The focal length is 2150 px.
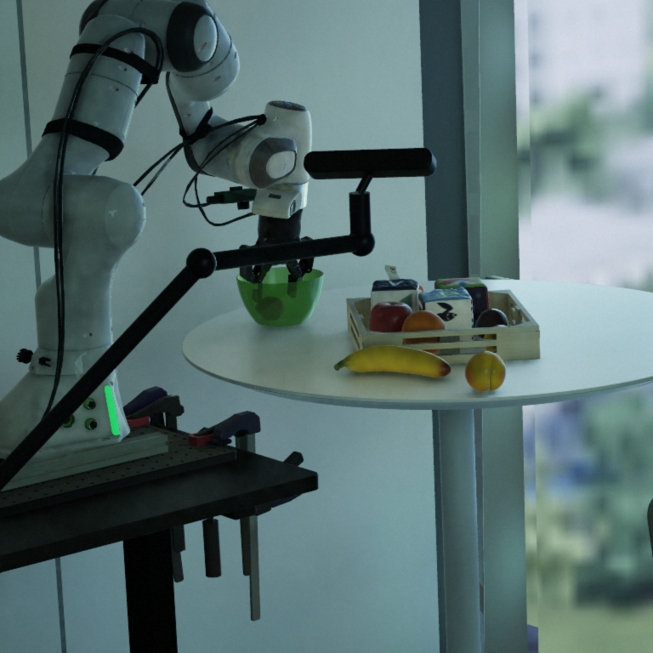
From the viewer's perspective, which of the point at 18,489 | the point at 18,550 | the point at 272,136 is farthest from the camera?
the point at 272,136

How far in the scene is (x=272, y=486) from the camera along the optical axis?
3.006 metres

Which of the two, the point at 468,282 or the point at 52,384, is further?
the point at 468,282

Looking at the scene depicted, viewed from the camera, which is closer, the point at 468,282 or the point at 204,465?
the point at 204,465

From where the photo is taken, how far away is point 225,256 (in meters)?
2.660

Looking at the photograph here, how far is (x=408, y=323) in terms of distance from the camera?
3.407 metres

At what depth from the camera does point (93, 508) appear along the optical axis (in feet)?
9.641

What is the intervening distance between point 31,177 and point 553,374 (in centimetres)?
84.8

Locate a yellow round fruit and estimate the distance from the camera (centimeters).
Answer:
[489,367], 318.7 centimeters

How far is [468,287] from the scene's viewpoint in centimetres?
357.0

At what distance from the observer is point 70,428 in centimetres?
310.1

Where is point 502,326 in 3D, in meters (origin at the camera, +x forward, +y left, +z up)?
(3.392, -0.278, -0.001)

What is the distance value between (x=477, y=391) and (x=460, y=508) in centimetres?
49.3

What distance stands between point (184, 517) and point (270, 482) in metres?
0.163

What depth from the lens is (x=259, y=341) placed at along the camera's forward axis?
3.614 m

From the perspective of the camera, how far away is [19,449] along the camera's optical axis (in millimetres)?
2673

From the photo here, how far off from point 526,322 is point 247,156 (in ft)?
1.762

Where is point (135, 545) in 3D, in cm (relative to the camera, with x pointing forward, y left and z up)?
(324.5, 28.8, -33.0)

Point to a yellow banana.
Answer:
(434,366)
